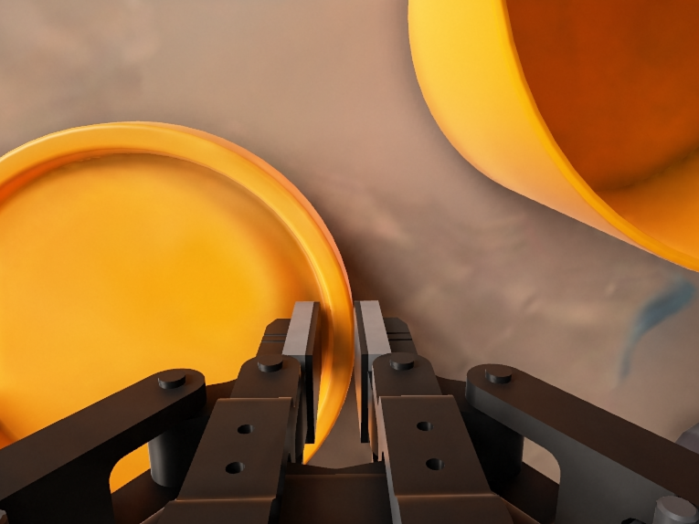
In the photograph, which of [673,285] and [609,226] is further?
[673,285]

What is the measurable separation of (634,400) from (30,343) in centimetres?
19.8

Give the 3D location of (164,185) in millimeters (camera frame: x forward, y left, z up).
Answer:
(147, 49, 20)

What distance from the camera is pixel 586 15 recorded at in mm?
159

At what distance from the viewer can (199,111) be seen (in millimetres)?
168

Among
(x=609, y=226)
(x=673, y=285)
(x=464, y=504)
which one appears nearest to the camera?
(x=464, y=504)

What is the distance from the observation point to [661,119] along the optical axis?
0.167 m

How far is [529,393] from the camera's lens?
101 mm

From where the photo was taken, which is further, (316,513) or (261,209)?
(261,209)

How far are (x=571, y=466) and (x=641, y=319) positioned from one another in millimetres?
120

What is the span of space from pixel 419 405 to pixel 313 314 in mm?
59

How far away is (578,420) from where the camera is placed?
9.3 cm

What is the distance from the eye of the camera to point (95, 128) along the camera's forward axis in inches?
5.33

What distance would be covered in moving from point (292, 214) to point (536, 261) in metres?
0.087

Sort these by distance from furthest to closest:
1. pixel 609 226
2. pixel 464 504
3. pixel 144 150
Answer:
pixel 144 150
pixel 609 226
pixel 464 504

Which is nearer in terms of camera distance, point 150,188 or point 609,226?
point 609,226

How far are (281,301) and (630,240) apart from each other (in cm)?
9.4

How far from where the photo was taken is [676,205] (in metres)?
0.144

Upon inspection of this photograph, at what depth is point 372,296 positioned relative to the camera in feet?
0.606

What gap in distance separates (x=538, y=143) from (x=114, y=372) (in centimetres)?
13.3

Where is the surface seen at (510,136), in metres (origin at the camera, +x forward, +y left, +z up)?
(0.098, -0.028, 0.022)

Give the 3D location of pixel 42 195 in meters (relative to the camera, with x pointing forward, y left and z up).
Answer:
(0.146, 0.081, 0.017)

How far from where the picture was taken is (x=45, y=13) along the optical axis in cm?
15.9
